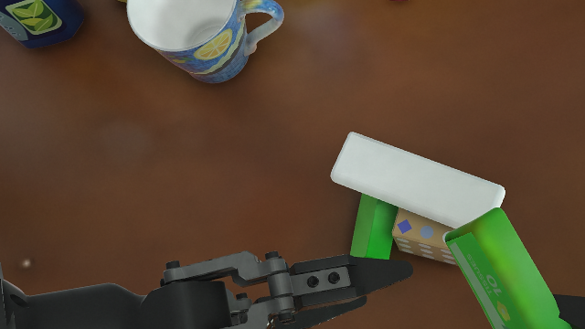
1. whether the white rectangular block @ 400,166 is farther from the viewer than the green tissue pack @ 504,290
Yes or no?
Yes
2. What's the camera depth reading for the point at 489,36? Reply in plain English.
About 33.3 inches.
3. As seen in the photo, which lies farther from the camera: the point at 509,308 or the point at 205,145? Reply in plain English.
The farther one is the point at 205,145.
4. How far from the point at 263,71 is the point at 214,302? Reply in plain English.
My estimate is 18.2 inches.
